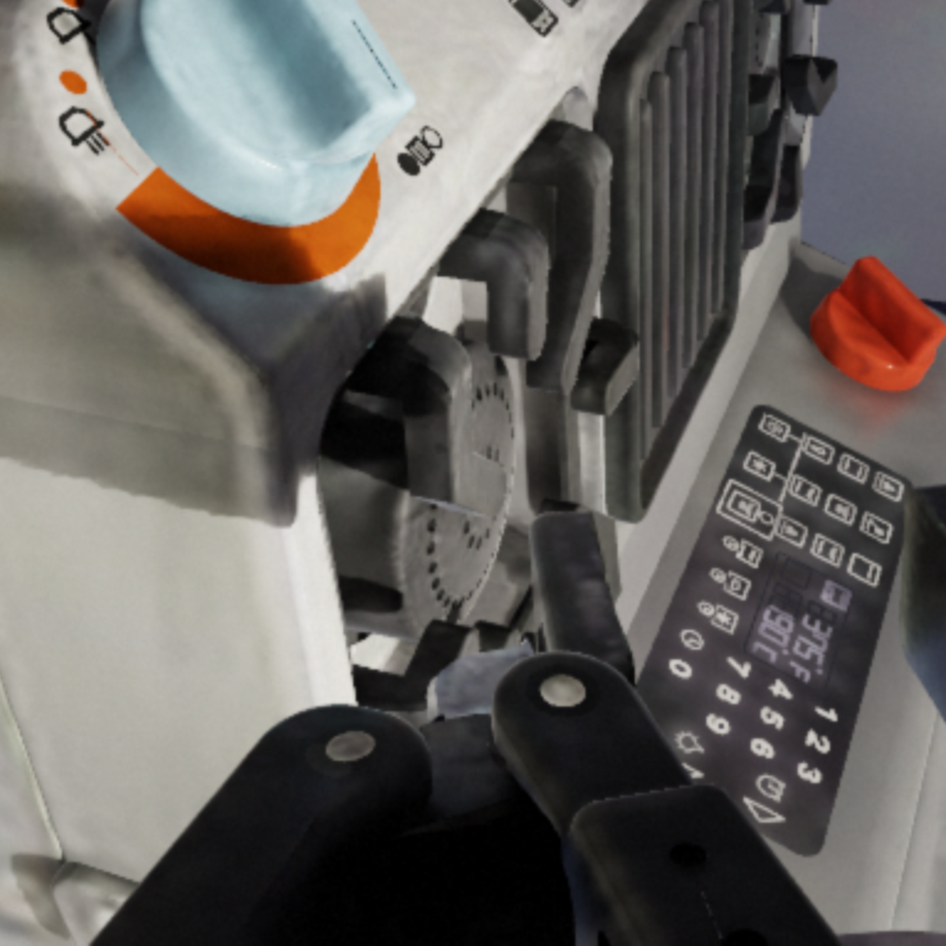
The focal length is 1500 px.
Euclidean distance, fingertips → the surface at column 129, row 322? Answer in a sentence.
The surface at column 129, row 322 is located 85 millimeters from the end effector's fingertips.
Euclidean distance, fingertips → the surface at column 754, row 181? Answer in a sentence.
The surface at column 754, row 181 is located 289 millimeters from the end effector's fingertips.
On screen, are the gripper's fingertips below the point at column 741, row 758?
No.
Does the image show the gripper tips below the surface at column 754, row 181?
Yes.
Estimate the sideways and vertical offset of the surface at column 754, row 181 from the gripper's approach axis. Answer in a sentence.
The in-plane displacement from the gripper axis to the surface at column 754, row 181 amounts to 64 millimeters to the right and 21 millimeters down.
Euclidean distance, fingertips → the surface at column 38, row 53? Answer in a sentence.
The surface at column 38, row 53 is located 111 millimeters from the end effector's fingertips.
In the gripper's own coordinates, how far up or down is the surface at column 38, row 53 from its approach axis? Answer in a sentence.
The up/down offset of the surface at column 38, row 53 from the tool axis, in the gripper frame, is 51 millimeters up.
